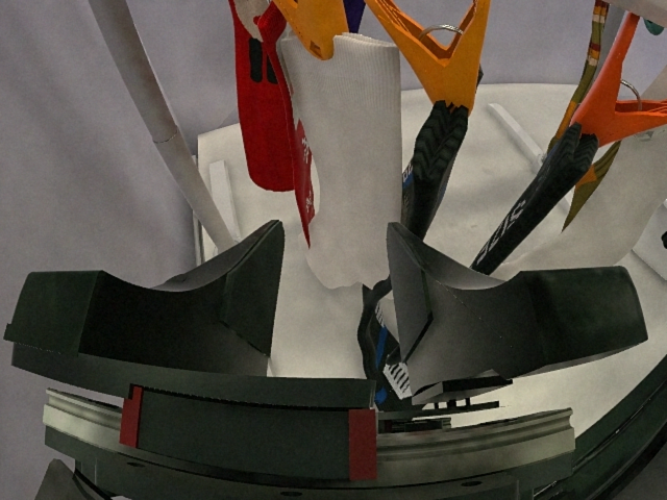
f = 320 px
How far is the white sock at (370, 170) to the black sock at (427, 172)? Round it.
roughly 6 cm
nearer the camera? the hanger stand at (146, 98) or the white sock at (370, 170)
the white sock
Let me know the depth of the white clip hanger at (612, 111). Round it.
roughly 8 cm
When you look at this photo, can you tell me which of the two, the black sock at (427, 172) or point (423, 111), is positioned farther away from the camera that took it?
point (423, 111)
